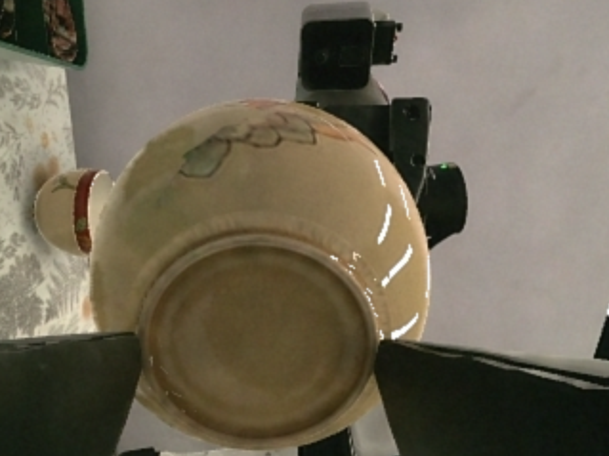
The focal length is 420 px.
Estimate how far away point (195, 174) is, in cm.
10.0
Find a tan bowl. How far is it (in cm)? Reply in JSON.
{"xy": [230, 254], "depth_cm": 9.4}
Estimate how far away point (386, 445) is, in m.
0.458
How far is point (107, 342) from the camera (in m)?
0.080
